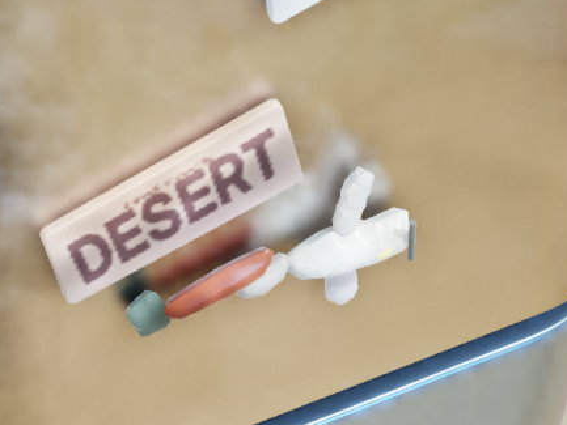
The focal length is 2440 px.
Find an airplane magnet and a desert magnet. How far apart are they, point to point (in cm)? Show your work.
Airplane magnet: at (146, 313), depth ≈ 80.5 cm
Desert magnet: at (271, 166), depth ≈ 77.7 cm
Gap across the image ≈ 6.1 cm
Depth gap = 80.5 − 77.7 = 2.8 cm
Total distance = √(gap across the image² + depth gap²) = √(6.1² + 2.8²) = 6.7 cm
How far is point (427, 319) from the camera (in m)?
0.909
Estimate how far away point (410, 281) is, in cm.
88.2
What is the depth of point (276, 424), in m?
0.931
